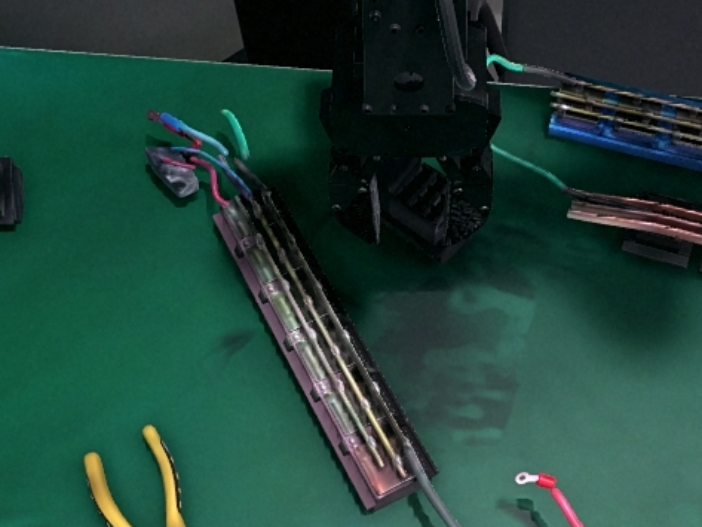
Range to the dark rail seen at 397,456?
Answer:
23.9 inches.
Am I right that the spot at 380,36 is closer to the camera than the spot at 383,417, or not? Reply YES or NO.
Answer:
YES.
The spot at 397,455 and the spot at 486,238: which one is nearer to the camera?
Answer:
The spot at 397,455.
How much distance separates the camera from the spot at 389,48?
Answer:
16.4 inches.
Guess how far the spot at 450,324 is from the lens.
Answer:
27.2 inches.
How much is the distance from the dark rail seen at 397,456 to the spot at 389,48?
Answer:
11.2 inches.
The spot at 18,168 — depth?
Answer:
29.6 inches.
